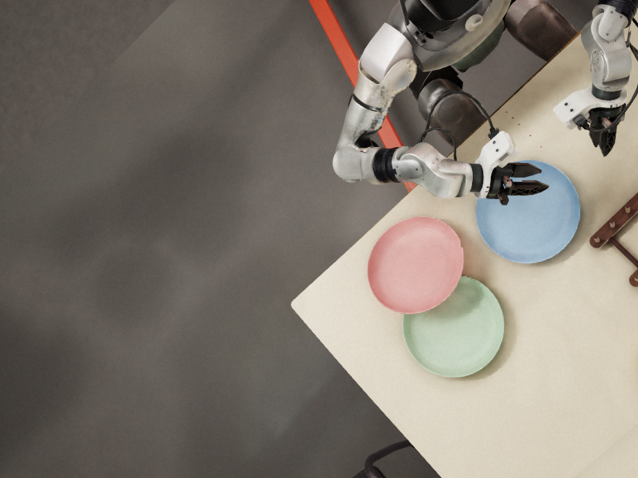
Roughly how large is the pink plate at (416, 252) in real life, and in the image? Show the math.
True size ≈ 19.5 cm
Opposite edges: (379, 301), (452, 228)
Size in pixels = sqrt((452 - 379)^2 + (301 - 228)^2) = 103 px
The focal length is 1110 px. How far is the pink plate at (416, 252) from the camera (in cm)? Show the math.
Depth = focal length * true size / size in pixels = 1110 * 19.5 / 103 = 210.1 cm
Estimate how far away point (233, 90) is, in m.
3.06
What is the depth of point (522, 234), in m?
2.06
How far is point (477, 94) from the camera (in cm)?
288.6
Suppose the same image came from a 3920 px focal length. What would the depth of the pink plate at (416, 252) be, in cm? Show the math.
Depth = focal length * true size / size in pixels = 3920 * 19.5 / 103 = 742.1 cm
